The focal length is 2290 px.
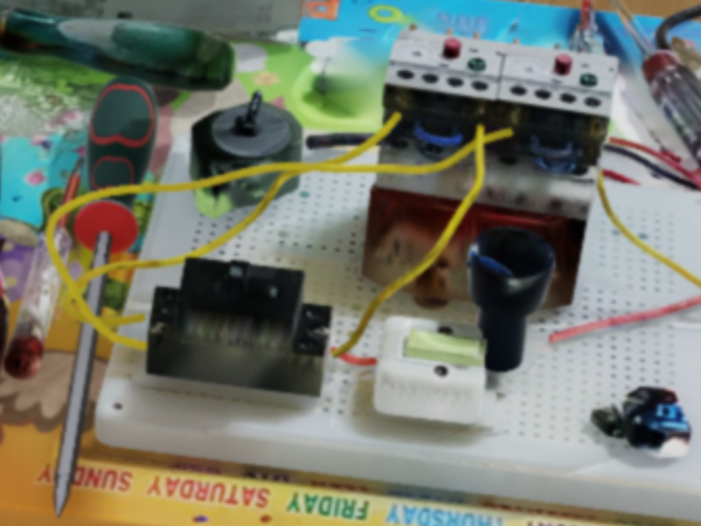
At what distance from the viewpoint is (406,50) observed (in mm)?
919

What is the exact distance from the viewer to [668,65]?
107.8cm

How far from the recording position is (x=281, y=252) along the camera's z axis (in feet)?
3.13

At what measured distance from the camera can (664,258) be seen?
3.042 ft

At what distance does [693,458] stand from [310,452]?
0.483 ft

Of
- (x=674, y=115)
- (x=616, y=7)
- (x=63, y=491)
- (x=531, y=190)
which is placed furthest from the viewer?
(x=616, y=7)

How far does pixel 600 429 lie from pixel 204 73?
275 mm

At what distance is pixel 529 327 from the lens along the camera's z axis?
0.93 m

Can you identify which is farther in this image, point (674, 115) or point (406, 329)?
point (674, 115)

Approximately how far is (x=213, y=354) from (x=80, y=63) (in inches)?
9.48

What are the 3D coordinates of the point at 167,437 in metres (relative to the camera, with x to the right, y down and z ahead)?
(-0.069, 0.066, 0.868)

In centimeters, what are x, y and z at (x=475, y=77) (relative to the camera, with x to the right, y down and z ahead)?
(5.0, -7.4, 91.3)

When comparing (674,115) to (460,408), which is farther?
(674,115)

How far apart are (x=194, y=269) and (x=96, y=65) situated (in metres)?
0.21

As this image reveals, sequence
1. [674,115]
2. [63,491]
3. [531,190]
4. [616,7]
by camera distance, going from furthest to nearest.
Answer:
[616,7] > [674,115] > [531,190] > [63,491]

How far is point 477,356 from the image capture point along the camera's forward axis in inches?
34.23

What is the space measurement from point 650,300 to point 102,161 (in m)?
0.24

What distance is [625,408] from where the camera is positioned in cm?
87.6

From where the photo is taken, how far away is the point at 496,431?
2.878ft

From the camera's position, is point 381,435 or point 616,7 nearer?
point 381,435

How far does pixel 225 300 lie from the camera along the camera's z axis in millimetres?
863

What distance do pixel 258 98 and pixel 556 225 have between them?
0.456ft

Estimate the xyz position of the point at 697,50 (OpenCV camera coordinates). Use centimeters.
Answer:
(17.1, -10.5, 112.2)
